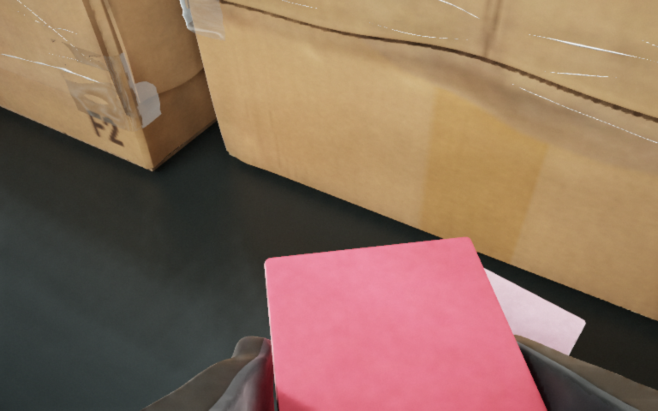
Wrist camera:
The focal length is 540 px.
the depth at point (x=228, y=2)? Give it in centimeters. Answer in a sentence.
From where the picture was taken, point (x=228, y=2) is about 24.3 cm away.
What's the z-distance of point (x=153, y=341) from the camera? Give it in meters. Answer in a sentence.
Looking through the camera, point (x=153, y=341) is about 0.233 m away.
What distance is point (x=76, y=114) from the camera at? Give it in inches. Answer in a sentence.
The distance from the camera to point (x=76, y=114) is 12.3 in.
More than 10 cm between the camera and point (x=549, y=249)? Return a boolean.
True
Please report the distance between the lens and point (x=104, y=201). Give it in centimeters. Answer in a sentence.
Point (x=104, y=201) lies at roughly 29.8 cm from the camera.
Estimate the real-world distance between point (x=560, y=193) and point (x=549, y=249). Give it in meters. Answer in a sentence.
Between point (x=560, y=193) and point (x=549, y=249), the distance is 0.033 m.
